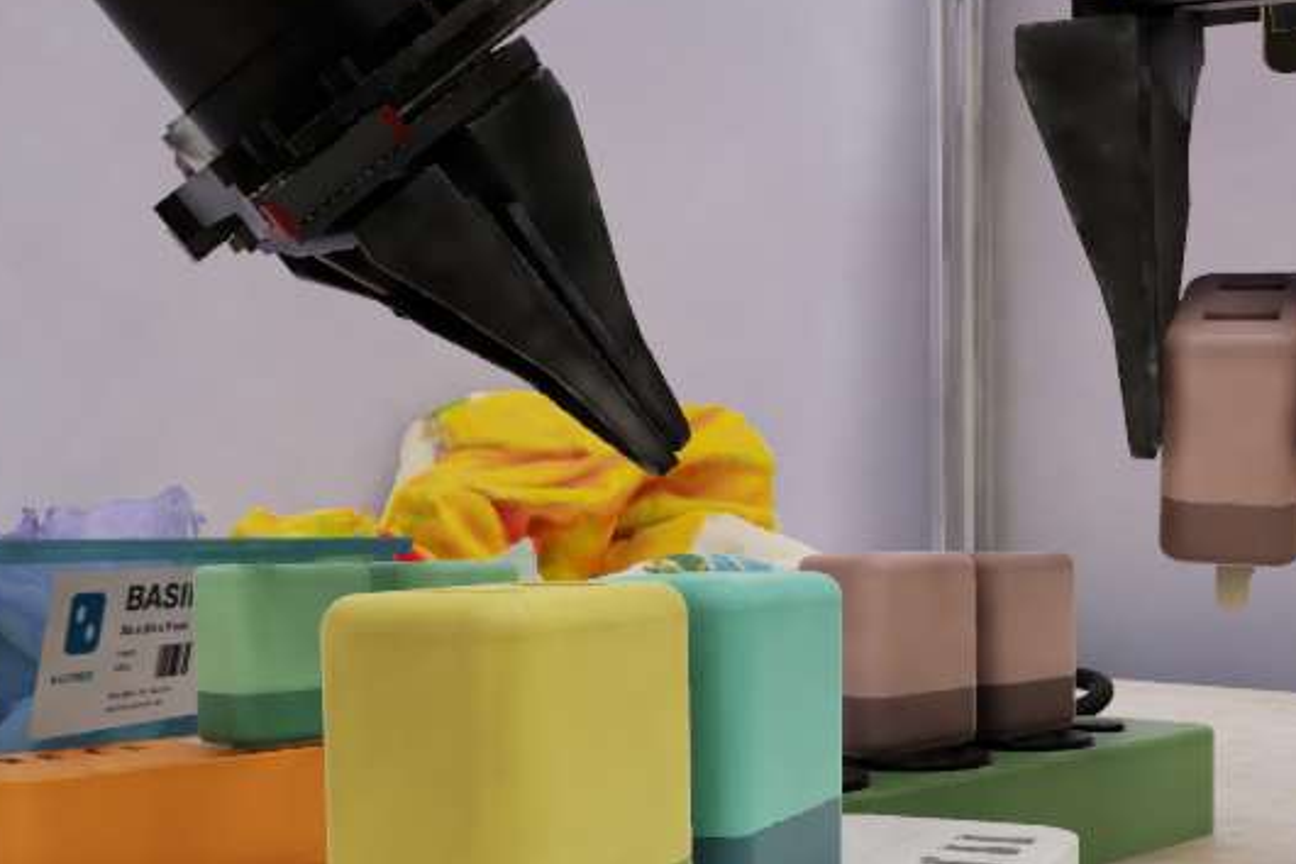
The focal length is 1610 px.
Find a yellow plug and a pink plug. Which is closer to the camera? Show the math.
Yellow plug: pixel (525, 779), depth ≈ 15.7 cm
Pink plug: pixel (1253, 482), depth ≈ 29.4 cm
Compare the depths: 15.7 < 29.4
Closer to the camera: yellow plug
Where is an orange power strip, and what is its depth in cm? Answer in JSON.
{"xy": [96, 833], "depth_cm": 37.4}
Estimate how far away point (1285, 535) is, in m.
0.297
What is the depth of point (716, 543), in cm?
82.0
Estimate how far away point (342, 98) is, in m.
0.300
